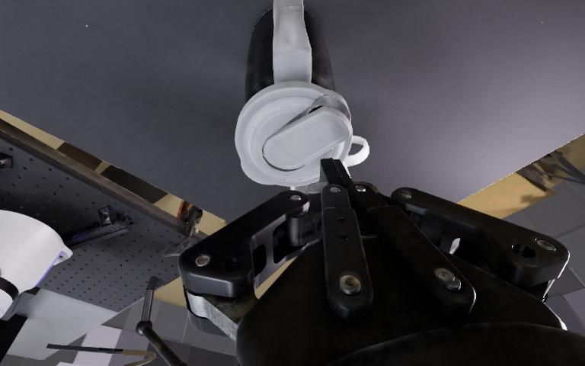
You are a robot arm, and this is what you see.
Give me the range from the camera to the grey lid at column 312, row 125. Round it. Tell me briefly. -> Approximately 0.18 m.
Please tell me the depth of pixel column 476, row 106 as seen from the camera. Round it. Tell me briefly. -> Roughly 0.45 m.
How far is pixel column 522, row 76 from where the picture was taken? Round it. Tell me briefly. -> About 0.42 m from the camera.
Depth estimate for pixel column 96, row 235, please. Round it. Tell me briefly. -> About 0.61 m from the camera.
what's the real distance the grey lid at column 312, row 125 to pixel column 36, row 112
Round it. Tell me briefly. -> Close to 0.48 m.
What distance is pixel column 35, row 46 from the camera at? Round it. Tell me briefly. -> Somewhere near 0.37 m.
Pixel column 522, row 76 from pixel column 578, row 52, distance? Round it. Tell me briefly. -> It comes to 0.07 m.
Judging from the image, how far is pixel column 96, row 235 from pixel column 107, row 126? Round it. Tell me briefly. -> Around 0.28 m.
